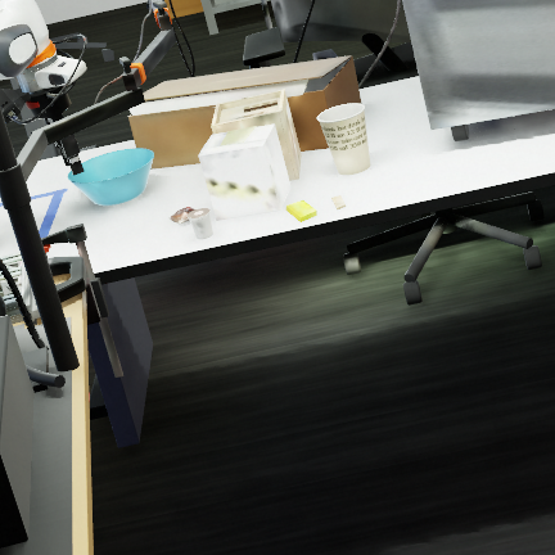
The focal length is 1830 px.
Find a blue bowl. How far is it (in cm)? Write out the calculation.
Pixel: (105, 189)
Opposite edges: (79, 189), (151, 165)
Apparent size = √((151 - 79)² + (189 - 165)²) = 76 px
Physical size ≈ 14.7 cm
Distance = focal length · physical size / apparent size = 1830 · 14.7 / 76 = 354.0 cm
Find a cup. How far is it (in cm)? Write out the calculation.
Pixel: (335, 123)
Opposite edges: (340, 105), (347, 174)
Apparent size = √((347 - 340)² + (174 - 105)²) = 69 px
Physical size ≈ 13.7 cm
Distance = focal length · physical size / apparent size = 1830 · 13.7 / 69 = 363.3 cm
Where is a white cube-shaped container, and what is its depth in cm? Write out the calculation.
Pixel: (238, 176)
Opposite edges: (234, 129), (255, 214)
Apparent size = √((255 - 234)² + (214 - 129)²) = 88 px
Physical size ≈ 17.1 cm
Distance = focal length · physical size / apparent size = 1830 · 17.1 / 88 = 355.6 cm
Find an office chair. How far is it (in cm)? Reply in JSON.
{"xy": [450, 220], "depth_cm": 490.0}
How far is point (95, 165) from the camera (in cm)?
367.6
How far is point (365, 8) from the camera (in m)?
4.813
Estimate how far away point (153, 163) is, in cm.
373.9
